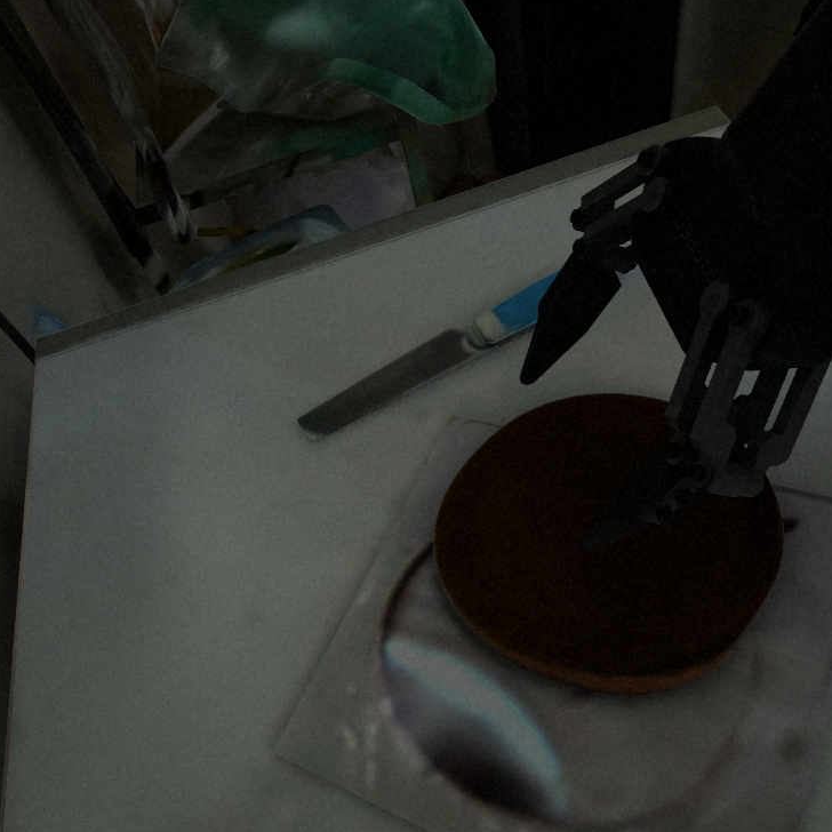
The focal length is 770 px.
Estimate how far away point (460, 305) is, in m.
0.492
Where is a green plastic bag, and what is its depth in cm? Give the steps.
Pixel: (240, 25)
Endpoints: (173, 16), (483, 37)
Apparent size = √((483 - 173)² + (37 - 16)²) = 311 px
Real size ≈ 29.6 cm
Depth = focal length · real size / apparent size = 770 · 29.6 / 311 = 73.3 cm
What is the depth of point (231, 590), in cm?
41.9
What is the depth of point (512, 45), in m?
1.475
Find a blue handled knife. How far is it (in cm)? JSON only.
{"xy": [423, 368], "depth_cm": 46.8}
